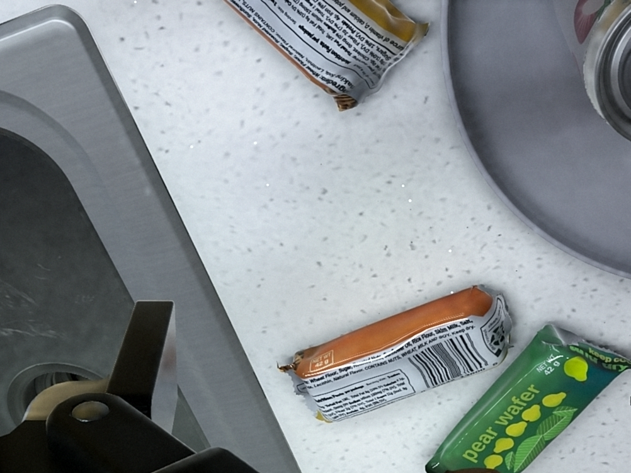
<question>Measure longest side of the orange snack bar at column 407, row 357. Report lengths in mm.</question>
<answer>123</answer>
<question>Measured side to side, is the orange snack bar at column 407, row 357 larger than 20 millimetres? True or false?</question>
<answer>true</answer>
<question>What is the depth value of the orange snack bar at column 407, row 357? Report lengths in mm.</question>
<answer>427</answer>
